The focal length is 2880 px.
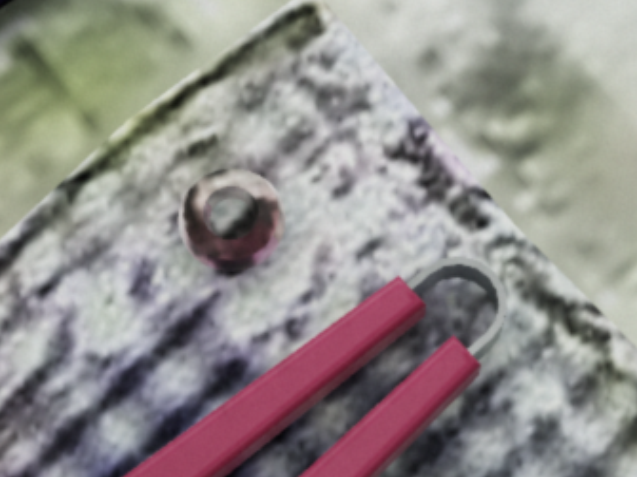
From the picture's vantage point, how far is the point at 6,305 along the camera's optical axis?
1.188 ft

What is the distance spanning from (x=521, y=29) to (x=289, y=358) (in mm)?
56

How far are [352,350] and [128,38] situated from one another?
5.5 centimetres

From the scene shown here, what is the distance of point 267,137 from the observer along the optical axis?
0.37m

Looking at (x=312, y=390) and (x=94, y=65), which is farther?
(x=94, y=65)

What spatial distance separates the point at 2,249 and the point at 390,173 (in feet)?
0.16

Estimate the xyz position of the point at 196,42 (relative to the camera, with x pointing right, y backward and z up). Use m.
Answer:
(-0.016, -0.375, 0.025)

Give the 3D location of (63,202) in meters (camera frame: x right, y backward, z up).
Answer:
(-0.032, -0.366, 0.005)

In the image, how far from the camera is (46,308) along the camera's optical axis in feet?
1.19

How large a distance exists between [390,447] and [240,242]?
0.107 ft

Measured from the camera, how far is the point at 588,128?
37.0cm

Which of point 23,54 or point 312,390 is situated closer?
point 312,390

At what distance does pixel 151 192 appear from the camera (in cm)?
36.6

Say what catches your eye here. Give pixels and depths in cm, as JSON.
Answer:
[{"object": "small button", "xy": [215, 204], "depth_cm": 36.3}]

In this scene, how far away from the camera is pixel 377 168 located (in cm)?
36.6

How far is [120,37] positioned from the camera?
1.231 feet

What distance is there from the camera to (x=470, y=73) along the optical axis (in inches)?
14.68
